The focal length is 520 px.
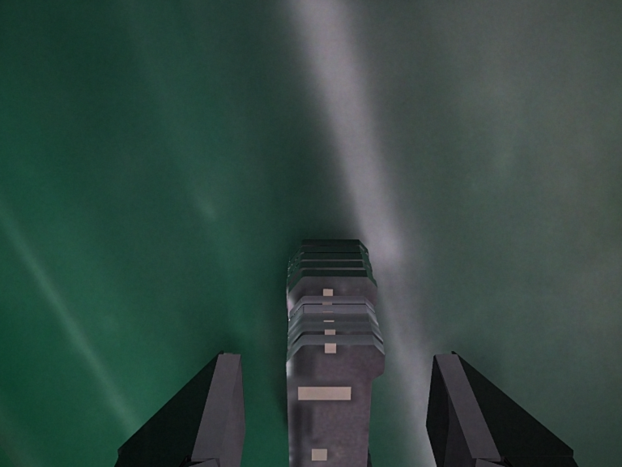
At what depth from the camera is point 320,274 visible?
129 mm

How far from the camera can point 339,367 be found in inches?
4.41

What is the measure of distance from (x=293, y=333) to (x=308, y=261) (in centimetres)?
2.4

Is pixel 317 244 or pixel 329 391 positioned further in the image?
pixel 317 244

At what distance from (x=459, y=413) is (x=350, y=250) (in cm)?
4.8

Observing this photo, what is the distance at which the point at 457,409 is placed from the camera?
12.4 centimetres

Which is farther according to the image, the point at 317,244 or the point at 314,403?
the point at 317,244

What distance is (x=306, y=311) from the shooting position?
4.82 inches

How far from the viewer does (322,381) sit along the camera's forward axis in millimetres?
113

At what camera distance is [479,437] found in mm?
116

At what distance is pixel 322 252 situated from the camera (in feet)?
0.459

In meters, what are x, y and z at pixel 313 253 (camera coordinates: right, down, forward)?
(0.001, 0.005, 0.139)

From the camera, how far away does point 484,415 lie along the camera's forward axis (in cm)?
12.3

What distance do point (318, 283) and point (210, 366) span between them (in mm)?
38

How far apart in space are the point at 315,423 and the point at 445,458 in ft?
0.128

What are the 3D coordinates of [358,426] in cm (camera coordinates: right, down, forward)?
(1.1, 4.4, 11.8)
